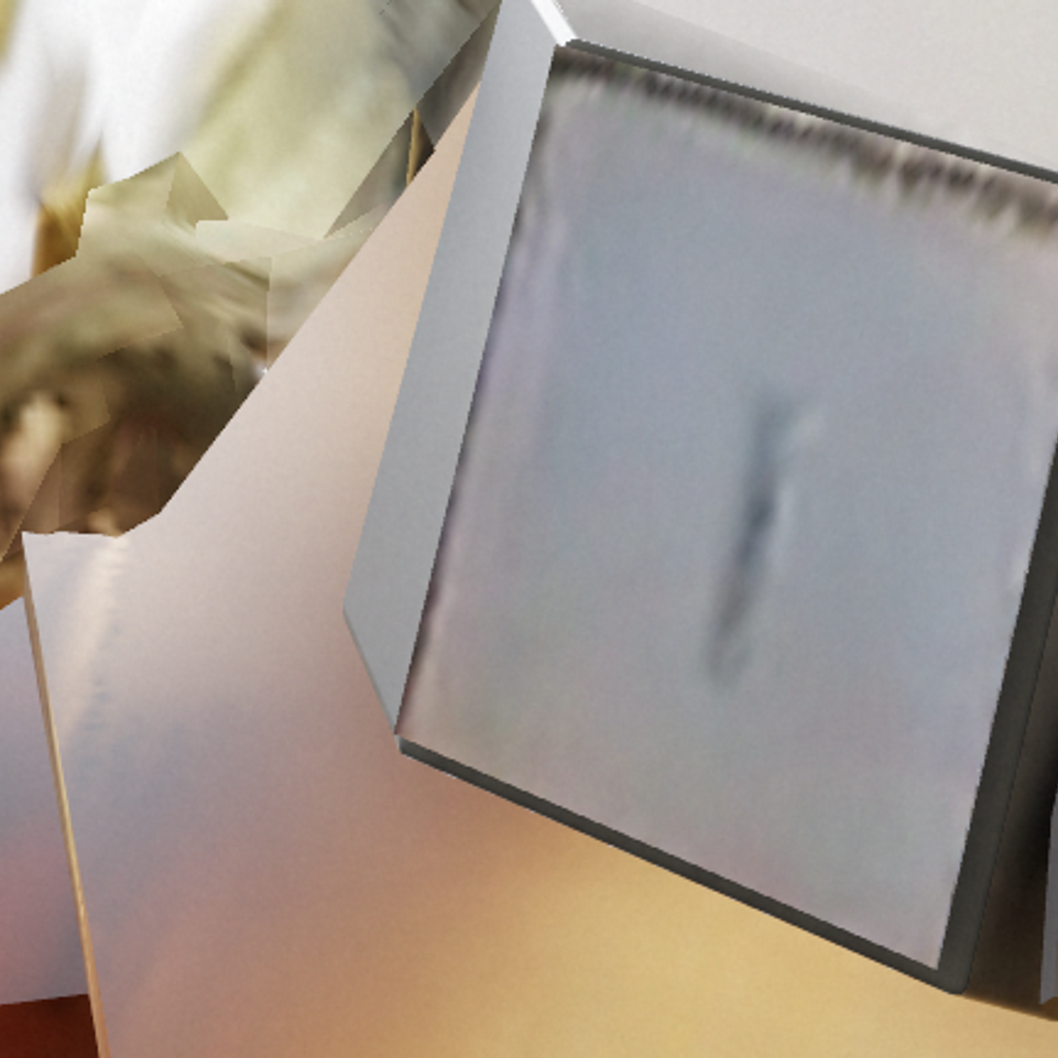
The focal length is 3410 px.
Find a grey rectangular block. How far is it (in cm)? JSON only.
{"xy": [895, 451], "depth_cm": 25.8}
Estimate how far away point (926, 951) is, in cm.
24.8
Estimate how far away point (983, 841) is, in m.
0.25
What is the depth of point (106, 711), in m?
0.31
